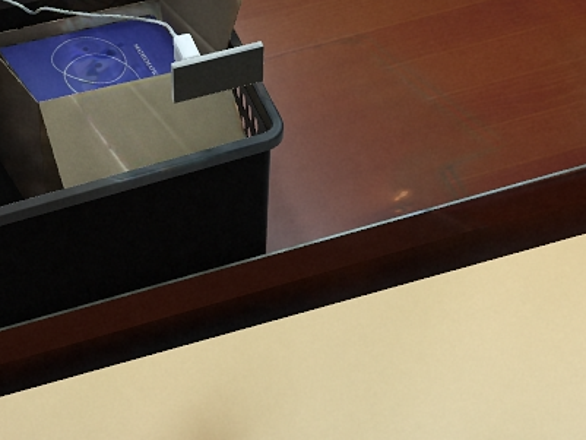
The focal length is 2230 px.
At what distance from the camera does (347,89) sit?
12.931 feet

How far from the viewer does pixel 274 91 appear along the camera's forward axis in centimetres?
393.5

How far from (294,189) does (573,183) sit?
1.551 feet

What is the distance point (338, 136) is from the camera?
3870mm

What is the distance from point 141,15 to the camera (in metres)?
3.687

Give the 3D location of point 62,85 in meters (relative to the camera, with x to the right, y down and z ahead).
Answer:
(-0.370, -0.216, 3.571)

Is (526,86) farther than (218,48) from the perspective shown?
Yes

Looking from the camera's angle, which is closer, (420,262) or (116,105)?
(116,105)

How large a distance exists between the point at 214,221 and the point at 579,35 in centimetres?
89.9

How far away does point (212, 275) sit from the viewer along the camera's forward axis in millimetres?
3571

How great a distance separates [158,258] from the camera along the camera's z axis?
139.00 inches

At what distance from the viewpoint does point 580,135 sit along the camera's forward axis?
3.886 meters

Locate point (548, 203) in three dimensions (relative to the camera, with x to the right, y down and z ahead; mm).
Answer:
(433, -27, 3766)

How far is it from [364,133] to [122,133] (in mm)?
562

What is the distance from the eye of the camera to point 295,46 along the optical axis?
4008 millimetres

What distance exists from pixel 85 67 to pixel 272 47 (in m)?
0.509

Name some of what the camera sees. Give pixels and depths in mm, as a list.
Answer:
- socket plate (190, 70): 3178 mm

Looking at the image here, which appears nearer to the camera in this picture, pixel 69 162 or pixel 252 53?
pixel 252 53
